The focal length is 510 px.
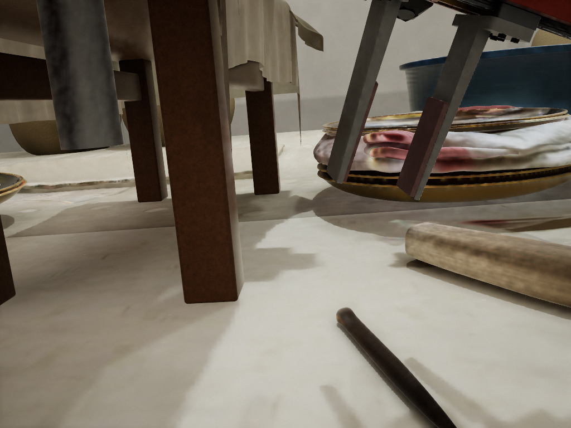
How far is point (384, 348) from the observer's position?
0.270 m

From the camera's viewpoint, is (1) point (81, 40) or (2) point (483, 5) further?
(2) point (483, 5)

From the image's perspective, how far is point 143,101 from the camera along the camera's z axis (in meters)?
0.791

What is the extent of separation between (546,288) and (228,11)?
25.9 centimetres

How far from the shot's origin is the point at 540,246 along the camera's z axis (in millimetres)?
341

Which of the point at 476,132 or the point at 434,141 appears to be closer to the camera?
the point at 434,141

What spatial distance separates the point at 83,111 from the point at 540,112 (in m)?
0.728

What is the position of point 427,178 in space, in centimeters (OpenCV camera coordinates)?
(7.9, -2.0, 28.4)

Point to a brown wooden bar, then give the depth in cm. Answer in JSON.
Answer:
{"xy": [429, 244], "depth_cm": 40.0}

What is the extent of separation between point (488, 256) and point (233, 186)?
7.42 inches

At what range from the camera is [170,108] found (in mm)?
345

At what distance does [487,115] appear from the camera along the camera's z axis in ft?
2.697

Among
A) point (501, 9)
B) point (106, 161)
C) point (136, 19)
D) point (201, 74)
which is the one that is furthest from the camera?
point (106, 161)

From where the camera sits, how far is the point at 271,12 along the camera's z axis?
0.561 meters

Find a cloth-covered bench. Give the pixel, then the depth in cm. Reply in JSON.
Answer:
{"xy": [276, 32], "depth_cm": 58.5}

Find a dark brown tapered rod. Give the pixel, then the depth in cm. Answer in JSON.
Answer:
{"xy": [382, 356], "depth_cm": 26.2}

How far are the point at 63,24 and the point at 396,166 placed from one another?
0.421 m

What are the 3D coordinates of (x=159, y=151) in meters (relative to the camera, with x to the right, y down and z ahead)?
(-0.204, -0.100, 0.826)

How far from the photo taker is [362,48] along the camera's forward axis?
0.264 meters

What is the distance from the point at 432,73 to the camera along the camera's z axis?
99.8 centimetres
